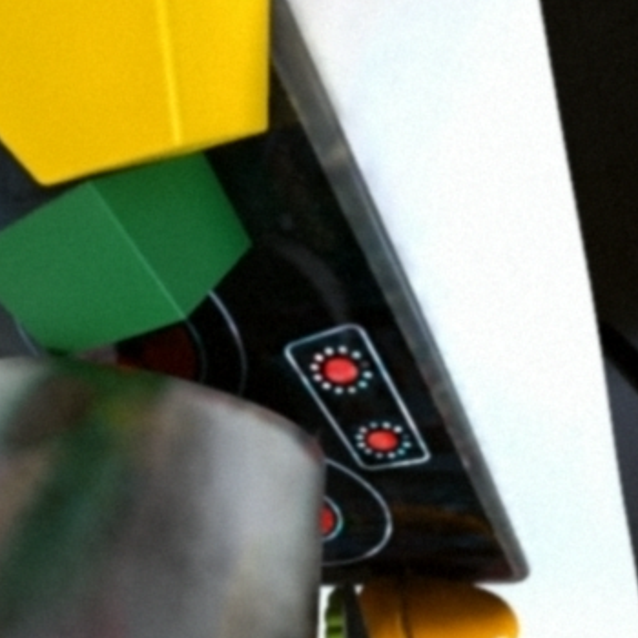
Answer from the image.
checking depth order, the metal pot or the toy carrot nearer the camera? Tell me briefly.
Looks like the metal pot.
Let's figure out how wide the green block near (133, 254) is. Answer in a sentence.
It measures about 26 mm.
Depth reading at the green block near (133, 254)? Answer in a sentence.
Its depth is about 55 mm.
For the log: distance between the green block near (133, 254) and the metal pot near (53, 617)? Answer in a sentence.
My estimate is 53 mm.
